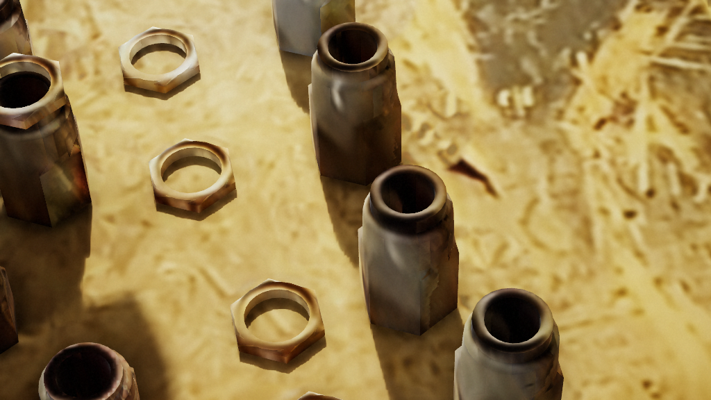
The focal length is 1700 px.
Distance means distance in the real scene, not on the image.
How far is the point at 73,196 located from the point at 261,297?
69 mm

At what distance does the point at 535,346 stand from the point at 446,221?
50 millimetres

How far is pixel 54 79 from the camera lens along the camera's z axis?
495mm

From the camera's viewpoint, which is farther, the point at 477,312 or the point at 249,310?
the point at 249,310

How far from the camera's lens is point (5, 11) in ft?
1.72

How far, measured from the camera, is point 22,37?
1.750 feet

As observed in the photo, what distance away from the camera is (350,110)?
505 millimetres

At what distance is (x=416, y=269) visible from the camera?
18.48 inches

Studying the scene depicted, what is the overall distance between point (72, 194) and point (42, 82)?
37 millimetres

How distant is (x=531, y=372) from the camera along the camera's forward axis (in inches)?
17.17

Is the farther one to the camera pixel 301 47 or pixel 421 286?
pixel 301 47

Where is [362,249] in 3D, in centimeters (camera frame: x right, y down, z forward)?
(0.2, 1.4, 48.0)

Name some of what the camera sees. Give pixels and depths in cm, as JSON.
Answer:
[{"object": "lock ring", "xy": [34, 112], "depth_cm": 48.7}]

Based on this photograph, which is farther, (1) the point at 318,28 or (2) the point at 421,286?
(1) the point at 318,28

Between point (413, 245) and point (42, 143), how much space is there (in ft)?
0.38

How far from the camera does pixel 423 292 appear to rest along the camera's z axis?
1.559ft

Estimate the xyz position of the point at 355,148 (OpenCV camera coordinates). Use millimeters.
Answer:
(0, -16, 517)

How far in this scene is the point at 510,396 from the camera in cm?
44.2
